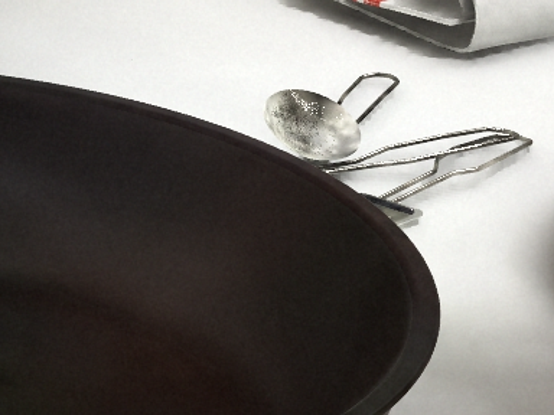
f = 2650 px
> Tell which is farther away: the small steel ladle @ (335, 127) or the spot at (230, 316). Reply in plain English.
The small steel ladle @ (335, 127) is further away.
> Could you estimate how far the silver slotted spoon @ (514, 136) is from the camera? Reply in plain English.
I'd say 1.025 m.
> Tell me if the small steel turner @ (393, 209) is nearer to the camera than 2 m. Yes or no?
Yes.
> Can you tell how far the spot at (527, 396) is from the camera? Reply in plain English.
Approximately 0.823 m.
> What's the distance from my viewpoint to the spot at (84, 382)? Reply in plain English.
It's 0.789 m away.
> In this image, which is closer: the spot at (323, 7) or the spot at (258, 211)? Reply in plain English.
The spot at (258, 211) is nearer the lens.
